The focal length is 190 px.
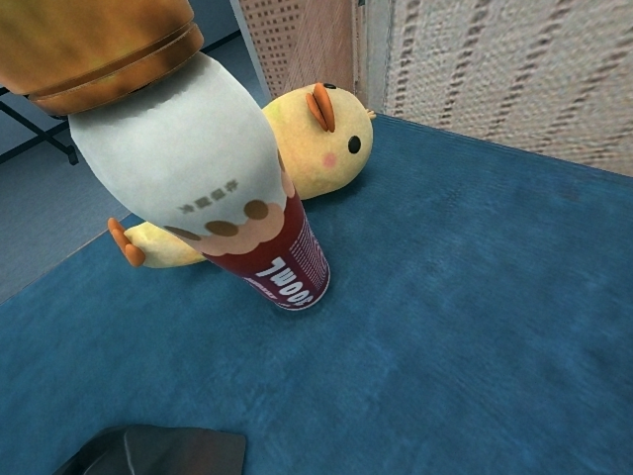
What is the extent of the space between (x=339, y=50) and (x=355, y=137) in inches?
21.91

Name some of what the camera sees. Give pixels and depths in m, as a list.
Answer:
- drink bottle [213,138]: 0.046 m

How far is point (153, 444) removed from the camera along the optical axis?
12.6 centimetres

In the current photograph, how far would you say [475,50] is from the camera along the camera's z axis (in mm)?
225

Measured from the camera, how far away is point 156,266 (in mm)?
149

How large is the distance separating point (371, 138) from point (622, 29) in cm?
25.6

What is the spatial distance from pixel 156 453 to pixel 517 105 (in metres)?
0.486

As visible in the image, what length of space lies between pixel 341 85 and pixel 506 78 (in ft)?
1.524

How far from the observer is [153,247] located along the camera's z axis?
0.447 ft

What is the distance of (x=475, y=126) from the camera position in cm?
28.4

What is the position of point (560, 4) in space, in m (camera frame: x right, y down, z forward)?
(0.226, -0.216, 0.180)

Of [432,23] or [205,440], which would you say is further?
[432,23]

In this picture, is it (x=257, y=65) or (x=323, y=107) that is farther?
(x=257, y=65)

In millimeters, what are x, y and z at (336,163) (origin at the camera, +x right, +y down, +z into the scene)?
(17, -61, 161)

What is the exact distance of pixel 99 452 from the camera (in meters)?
0.133

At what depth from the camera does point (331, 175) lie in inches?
6.61

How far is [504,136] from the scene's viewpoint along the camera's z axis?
27.8cm

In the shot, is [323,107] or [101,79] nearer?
[101,79]
